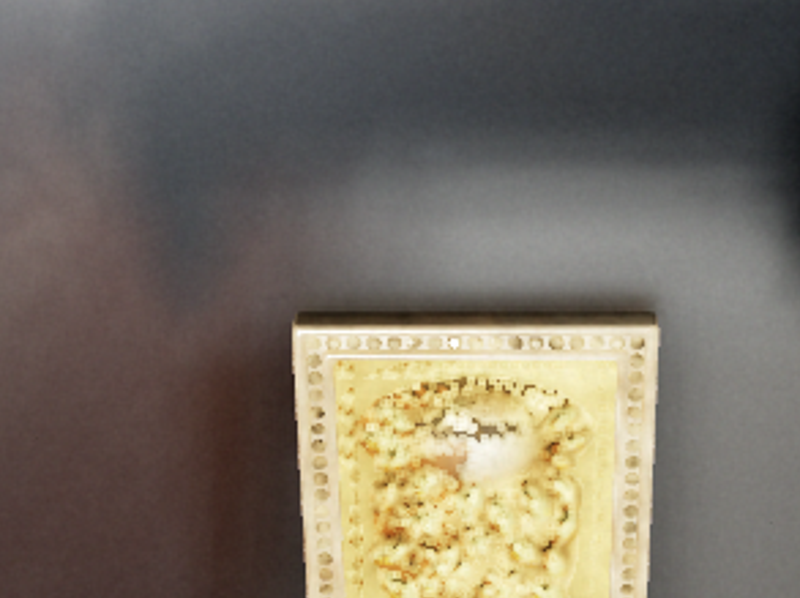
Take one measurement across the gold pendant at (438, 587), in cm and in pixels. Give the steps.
Real span ~ 3.8 cm
Endpoints: (306, 587), (646, 587)
Span in pixels = 646 - 306 = 340 px
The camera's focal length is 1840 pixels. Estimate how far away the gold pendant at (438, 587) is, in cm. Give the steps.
Distance = focal length * real span / span in pixels = 1840 * 3.8 / 340 = 20.6 cm
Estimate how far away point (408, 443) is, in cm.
19.7
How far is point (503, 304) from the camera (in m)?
0.193
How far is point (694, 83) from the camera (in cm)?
18.2
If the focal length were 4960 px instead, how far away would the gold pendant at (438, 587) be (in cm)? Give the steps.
Distance = focal length * real span / span in pixels = 4960 * 3.8 / 340 = 55.4 cm
